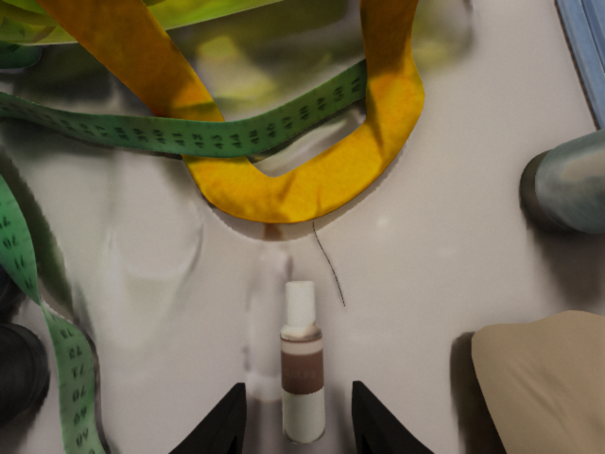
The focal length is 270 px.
the clear yellow bag @ (x=384, y=120) position wrt fingertips = right: 5 cm, up: 10 cm, forward: 7 cm
fingers to the green tape measure @ (x=257, y=135) forward along the approach axis = 6 cm
jaw tip to pixel (x=182, y=75) distance = 15 cm
end-effector offset to pixel (x=90, y=3) = left: 7 cm, up: 14 cm, forward: 3 cm
approach-axis distance from the jaw tips to pixel (x=277, y=187) = 6 cm
